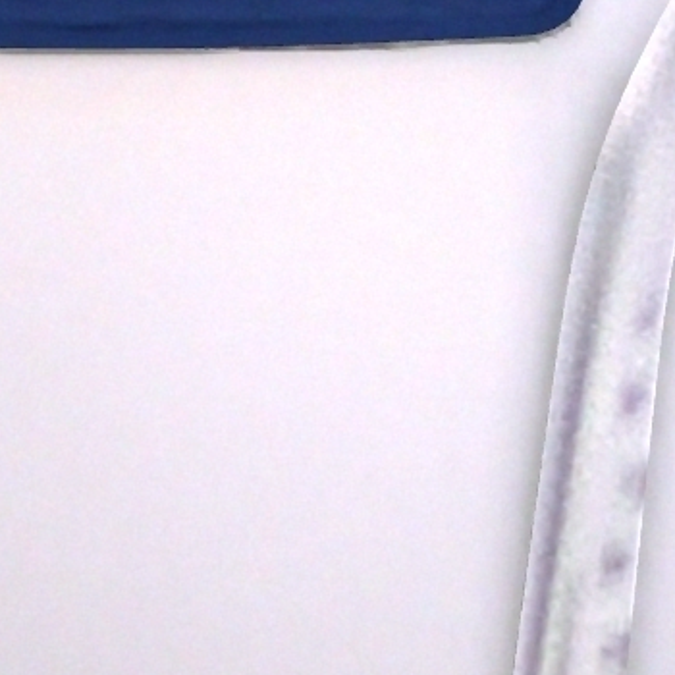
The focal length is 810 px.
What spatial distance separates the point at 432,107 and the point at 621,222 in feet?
0.180

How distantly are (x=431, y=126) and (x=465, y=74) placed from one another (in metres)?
0.018

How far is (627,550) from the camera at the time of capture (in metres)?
0.171

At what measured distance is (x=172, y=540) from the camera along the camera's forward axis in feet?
0.559

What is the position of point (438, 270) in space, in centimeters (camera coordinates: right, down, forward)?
(2.4, -1.6, 19.4)

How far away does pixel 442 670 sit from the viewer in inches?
6.47

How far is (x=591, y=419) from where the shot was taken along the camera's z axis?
179 millimetres

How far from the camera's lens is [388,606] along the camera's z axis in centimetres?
16.8

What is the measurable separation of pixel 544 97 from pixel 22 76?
0.134 metres

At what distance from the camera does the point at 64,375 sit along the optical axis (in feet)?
0.596

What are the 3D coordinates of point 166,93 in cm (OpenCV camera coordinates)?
(-4.4, -6.3, 20.8)

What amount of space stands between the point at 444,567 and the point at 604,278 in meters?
0.075

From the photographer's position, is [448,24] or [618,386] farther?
[448,24]

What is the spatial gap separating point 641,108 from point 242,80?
0.321 ft

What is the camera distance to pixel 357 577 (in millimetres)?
170

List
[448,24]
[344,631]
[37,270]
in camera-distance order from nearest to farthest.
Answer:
[344,631] < [37,270] < [448,24]

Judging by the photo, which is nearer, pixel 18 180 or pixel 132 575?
pixel 132 575

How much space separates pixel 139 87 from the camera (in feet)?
0.682

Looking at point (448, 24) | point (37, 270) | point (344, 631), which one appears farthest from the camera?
point (448, 24)

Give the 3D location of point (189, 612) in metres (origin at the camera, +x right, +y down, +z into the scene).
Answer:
(-0.031, 0.058, 0.166)

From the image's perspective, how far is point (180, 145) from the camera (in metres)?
0.203

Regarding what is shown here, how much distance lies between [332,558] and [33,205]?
0.366 feet
